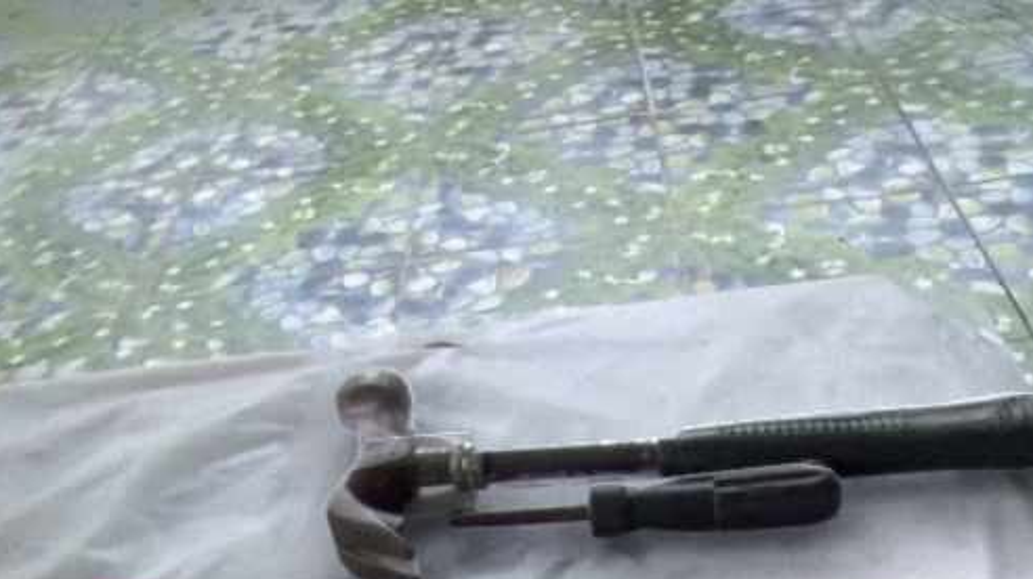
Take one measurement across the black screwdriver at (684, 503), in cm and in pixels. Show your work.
Physical size: about 13.9 cm
Endpoints: (449, 522), (841, 492)
Size in pixels = sqrt((841 - 449)^2 + (522 - 492)^2) = 393 px
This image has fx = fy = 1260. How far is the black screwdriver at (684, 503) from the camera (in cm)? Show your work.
Distance from the camera = focal length * physical size / size in pixels = 1260 * 13.9 / 393 = 44.6 cm
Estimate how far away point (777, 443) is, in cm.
45.1
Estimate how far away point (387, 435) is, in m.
0.471
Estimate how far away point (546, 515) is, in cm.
44.8
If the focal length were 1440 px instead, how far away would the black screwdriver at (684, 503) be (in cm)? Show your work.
Distance from the camera = focal length * physical size / size in pixels = 1440 * 13.9 / 393 = 50.9 cm
